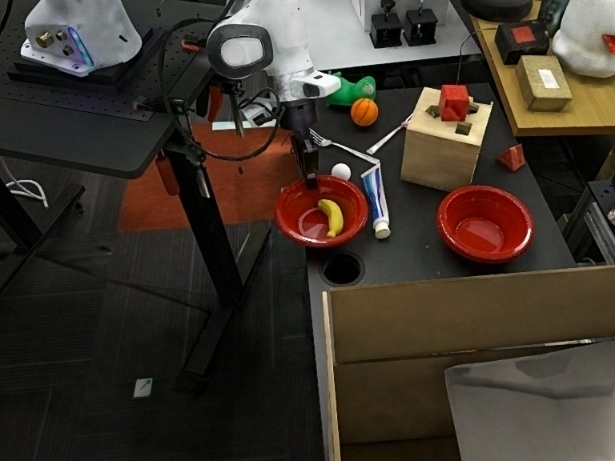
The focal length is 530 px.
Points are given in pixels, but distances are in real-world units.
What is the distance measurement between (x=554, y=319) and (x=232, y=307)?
48.12 inches

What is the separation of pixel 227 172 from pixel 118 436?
1.07 metres

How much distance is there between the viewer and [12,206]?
1.72 metres

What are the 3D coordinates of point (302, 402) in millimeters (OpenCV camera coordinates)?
(-15, 508, 1558)

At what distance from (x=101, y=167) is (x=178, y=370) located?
0.93m

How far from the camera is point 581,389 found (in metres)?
0.53

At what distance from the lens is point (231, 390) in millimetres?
1591

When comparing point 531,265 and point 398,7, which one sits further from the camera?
point 398,7

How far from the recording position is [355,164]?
114.4 centimetres

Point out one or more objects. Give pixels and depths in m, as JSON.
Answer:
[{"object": "wooden shape sorter cube", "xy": [453, 158], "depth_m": 1.009}, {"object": "red bowl", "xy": [309, 229], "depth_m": 1.025}, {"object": "beige box", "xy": [535, 71], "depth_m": 1.218}, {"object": "desk clamp", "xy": [419, 30], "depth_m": 1.593}]

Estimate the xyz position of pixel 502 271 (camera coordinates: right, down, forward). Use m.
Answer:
(0.359, 0.076, 0.954)

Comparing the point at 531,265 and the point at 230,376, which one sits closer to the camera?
the point at 531,265

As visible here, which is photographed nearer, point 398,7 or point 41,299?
point 398,7

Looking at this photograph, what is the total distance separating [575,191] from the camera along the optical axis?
2030mm

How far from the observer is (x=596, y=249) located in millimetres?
1184

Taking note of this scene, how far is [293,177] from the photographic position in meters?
2.14

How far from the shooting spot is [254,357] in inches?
65.18

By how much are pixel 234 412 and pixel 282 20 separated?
3.678 ft
